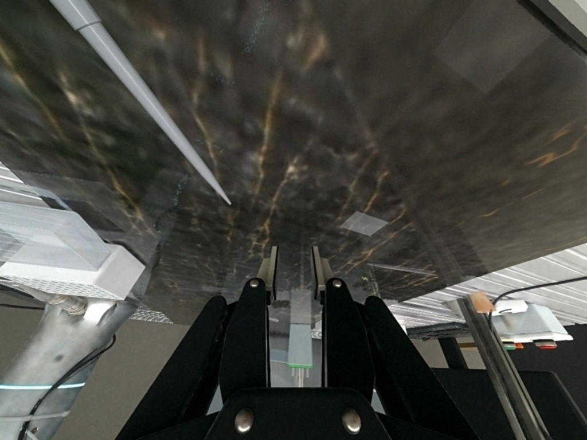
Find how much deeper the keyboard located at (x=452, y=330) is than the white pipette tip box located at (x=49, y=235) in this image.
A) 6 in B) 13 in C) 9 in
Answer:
B) 13 in
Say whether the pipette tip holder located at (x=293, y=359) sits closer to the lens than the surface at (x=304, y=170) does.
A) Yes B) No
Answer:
B) No
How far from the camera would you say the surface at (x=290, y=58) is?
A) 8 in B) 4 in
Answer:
B) 4 in
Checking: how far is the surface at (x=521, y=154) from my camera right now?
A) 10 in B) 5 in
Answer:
B) 5 in
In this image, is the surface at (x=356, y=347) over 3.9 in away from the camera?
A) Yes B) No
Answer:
B) No
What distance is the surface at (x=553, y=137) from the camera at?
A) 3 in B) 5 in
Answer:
B) 5 in
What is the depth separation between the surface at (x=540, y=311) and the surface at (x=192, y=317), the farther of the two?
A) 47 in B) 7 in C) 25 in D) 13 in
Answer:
D) 13 in
